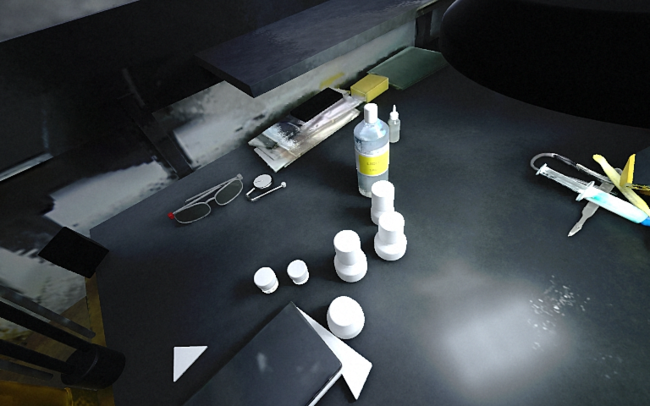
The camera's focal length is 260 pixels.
Question: whats closer to the camera the small white jar at pixel [339, 317] or the large clear bottle at pixel [377, 155]
Answer: The small white jar.

Question: So how much further back is the spectacles at pixel [190, 213] than the steel scalpel at pixel [588, 209], then?
Answer: About 0.093m.

Question: Where along the depth axis is the dark rectangular slab at pixel [289, 360], counting from the camera?
Answer: About 0.262m.

Question: the depth at the flat white triangle at pixel [183, 354]?
Answer: About 0.295m.

Question: how far away is pixel [647, 220] from the camera in this shot
Answer: About 0.302m.

Question: please estimate depth for pixel [230, 174]
Answer: About 0.504m.

Question: Depth-wise, pixel [250, 184] or pixel [389, 213]: which comes first?
Answer: Pixel [389, 213].

Question: I'd like the distance from the camera to pixel [415, 188].
Answer: About 0.406m.

